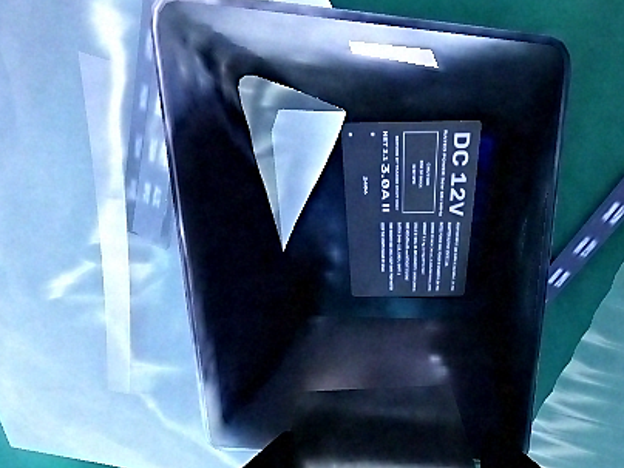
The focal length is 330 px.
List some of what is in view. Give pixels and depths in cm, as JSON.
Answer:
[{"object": "black rectangular block", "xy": [410, 186], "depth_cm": 12.0}]

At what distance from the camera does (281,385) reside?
145mm

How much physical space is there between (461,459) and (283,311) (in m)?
0.10

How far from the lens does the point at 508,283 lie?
136 mm

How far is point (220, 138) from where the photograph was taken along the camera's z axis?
0.380 ft

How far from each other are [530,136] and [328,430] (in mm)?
129

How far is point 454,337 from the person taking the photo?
14.7cm

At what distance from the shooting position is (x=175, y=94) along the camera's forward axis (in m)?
0.10

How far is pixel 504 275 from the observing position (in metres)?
0.14

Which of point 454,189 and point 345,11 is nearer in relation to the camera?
point 345,11

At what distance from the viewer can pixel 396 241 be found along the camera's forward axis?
129 mm

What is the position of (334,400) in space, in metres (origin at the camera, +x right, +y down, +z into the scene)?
(0.009, 0.059, 0.113)

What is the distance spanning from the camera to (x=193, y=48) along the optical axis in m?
0.10

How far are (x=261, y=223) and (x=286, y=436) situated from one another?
7.9cm

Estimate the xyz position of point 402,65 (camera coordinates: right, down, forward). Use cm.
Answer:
(2.8, -4.9, 9.8)

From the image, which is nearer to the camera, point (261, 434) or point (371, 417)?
point (371, 417)

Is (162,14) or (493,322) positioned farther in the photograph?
(493,322)

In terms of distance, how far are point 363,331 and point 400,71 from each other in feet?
0.38
